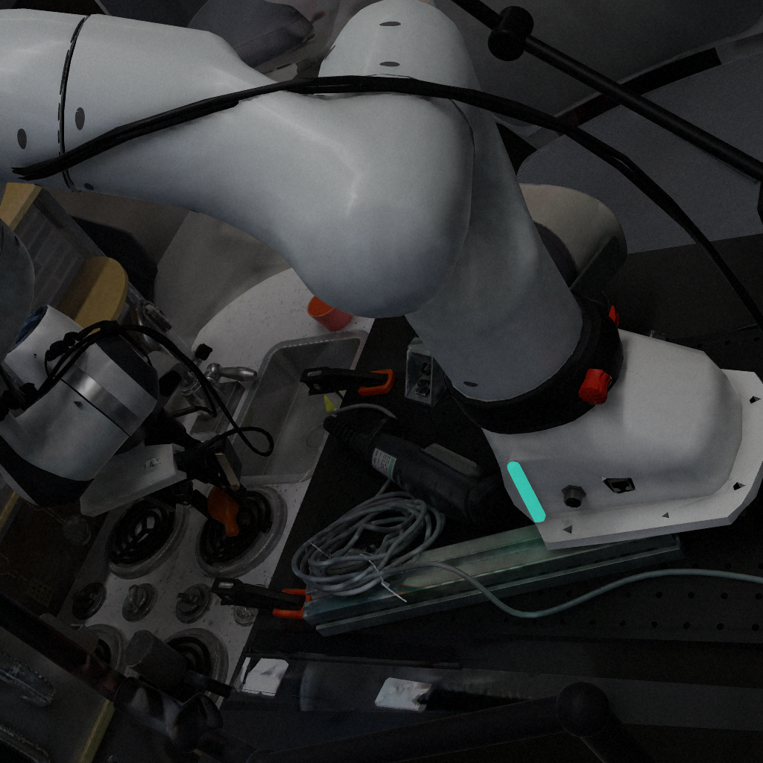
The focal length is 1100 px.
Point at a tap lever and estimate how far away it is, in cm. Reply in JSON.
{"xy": [215, 370], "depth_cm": 155.8}
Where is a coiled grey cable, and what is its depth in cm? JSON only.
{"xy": [355, 522], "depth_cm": 104.8}
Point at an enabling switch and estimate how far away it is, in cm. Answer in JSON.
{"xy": [392, 457], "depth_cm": 104.2}
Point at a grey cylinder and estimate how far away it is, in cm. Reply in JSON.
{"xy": [160, 656], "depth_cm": 122.4}
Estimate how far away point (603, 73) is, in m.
1.715
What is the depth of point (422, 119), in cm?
64.3
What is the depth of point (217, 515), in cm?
133.6
